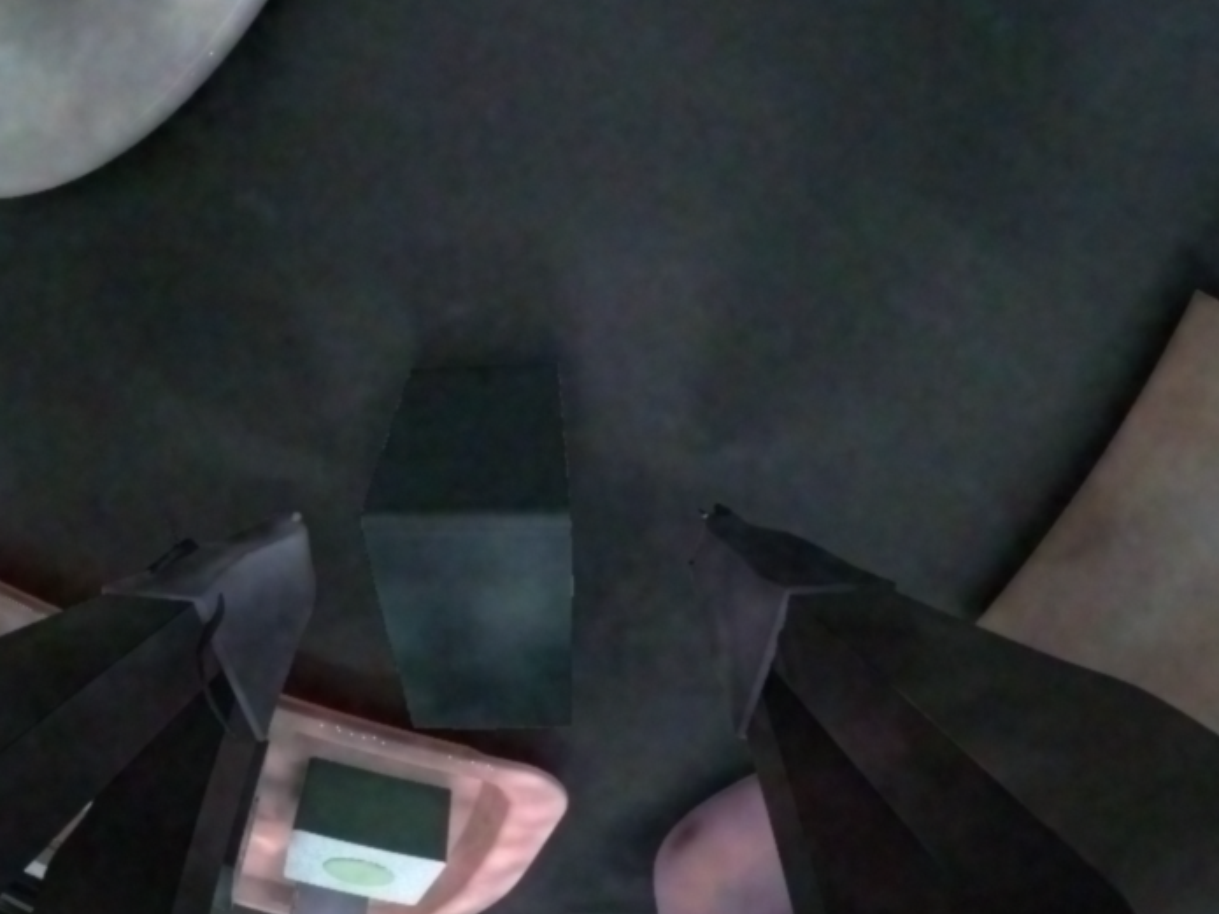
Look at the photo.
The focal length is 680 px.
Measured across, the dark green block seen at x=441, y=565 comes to 2 centimeters.
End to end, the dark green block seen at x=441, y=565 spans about 5 centimeters.
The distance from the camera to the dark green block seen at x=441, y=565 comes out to 7 centimeters.
